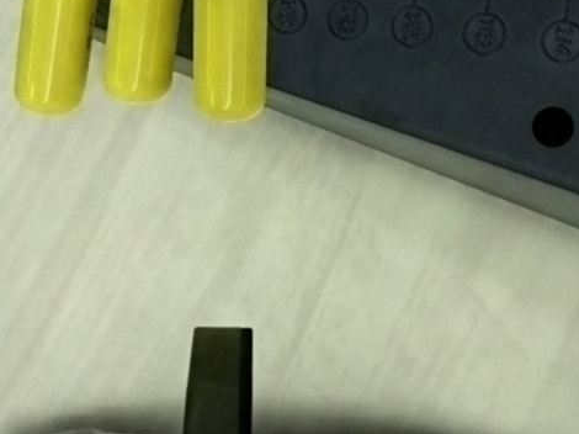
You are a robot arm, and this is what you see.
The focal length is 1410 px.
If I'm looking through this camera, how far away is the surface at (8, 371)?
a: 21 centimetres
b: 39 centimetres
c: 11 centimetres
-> b
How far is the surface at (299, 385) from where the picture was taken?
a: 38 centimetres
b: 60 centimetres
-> a
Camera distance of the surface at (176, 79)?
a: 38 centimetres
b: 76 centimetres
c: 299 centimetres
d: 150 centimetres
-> a
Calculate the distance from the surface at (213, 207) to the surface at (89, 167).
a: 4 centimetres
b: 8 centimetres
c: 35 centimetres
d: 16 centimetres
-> a
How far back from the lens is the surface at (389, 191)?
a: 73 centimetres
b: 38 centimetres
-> b
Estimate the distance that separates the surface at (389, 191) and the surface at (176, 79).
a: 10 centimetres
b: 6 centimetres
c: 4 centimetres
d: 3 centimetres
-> b
